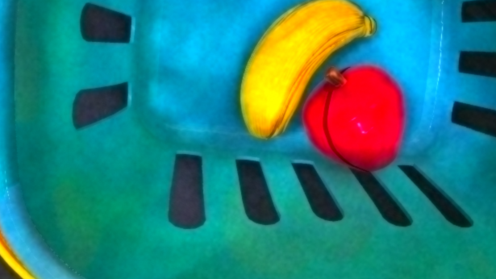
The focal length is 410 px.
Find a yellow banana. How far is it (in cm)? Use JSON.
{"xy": [264, 88], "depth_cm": 19.2}
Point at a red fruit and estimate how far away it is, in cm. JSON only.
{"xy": [373, 110], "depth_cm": 17.2}
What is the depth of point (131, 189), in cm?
16.1
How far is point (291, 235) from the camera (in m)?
0.15
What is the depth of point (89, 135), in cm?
15.2
